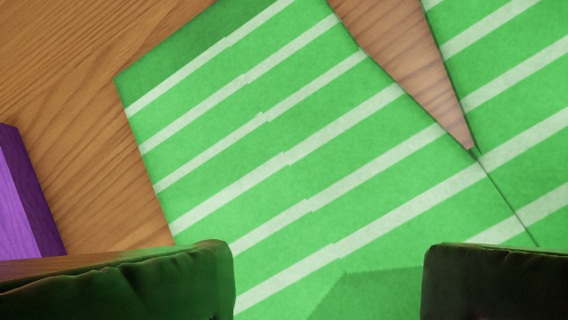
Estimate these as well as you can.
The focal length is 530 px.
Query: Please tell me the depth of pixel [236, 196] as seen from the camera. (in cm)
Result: around 26.0 cm
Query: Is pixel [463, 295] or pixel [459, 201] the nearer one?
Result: pixel [463, 295]
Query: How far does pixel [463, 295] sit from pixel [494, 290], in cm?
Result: around 0.8 cm
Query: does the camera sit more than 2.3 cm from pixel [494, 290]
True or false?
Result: true
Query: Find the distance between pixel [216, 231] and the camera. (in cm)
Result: around 26.0 cm
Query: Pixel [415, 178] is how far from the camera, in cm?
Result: around 22.7 cm
